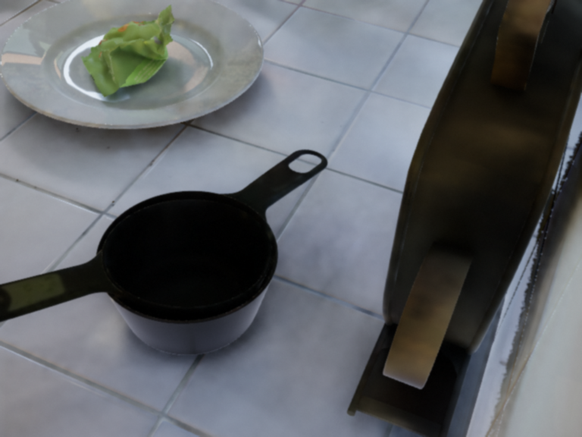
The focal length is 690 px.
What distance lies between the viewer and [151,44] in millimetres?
534

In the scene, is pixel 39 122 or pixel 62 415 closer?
pixel 62 415

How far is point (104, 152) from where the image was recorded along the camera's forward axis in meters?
0.507

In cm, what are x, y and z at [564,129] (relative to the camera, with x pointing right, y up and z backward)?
(9.5, 3.1, -23.9)

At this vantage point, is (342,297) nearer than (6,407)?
No

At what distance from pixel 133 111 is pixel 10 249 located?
0.142 m

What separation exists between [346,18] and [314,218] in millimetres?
284

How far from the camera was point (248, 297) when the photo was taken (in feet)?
1.215

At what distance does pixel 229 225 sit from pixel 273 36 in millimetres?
285

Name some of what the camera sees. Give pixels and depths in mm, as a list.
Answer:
- black measuring cup (148, 331): 359 mm

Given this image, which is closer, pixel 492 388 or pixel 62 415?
pixel 492 388

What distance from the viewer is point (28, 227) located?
0.448m

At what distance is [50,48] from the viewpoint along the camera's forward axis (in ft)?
1.888

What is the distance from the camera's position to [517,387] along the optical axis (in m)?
0.223

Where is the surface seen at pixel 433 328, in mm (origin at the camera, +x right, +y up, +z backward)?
(50, -38, -242)

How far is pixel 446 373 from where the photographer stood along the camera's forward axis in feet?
1.149

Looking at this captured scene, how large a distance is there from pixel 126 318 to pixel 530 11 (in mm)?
246

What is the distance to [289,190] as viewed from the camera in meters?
0.423
